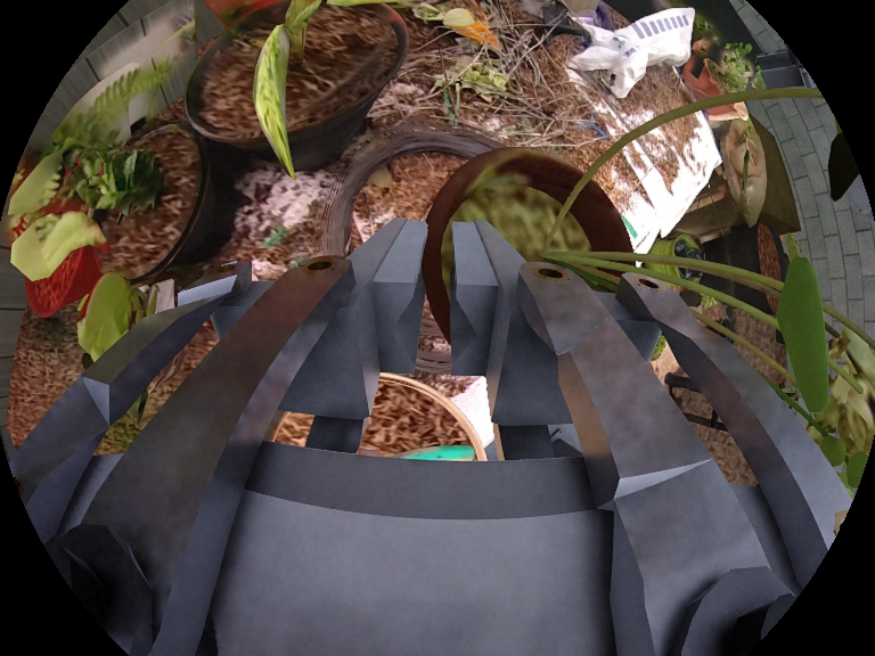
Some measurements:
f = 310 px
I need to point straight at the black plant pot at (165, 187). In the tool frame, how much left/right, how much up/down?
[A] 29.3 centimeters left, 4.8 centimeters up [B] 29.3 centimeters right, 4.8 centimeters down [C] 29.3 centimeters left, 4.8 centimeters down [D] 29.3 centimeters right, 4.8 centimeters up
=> [A]
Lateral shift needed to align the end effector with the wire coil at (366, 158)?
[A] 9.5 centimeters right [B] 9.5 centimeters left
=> [B]
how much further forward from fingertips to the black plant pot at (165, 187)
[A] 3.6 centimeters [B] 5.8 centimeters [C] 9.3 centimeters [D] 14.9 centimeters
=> [D]
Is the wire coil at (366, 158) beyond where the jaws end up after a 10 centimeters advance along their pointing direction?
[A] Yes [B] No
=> [A]
